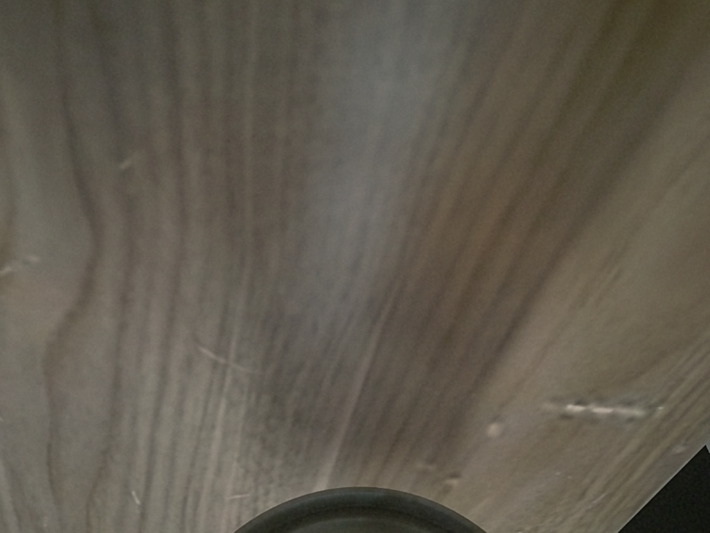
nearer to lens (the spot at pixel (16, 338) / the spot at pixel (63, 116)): The spot at pixel (63, 116).
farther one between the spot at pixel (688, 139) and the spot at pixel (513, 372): The spot at pixel (513, 372).
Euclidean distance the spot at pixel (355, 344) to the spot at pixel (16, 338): 3.6 inches.
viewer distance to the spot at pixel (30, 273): 6.2 inches.
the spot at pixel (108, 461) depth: 8.3 inches.
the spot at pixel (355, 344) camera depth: 6.7 inches.
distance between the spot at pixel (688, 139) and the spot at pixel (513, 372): 3.0 inches.
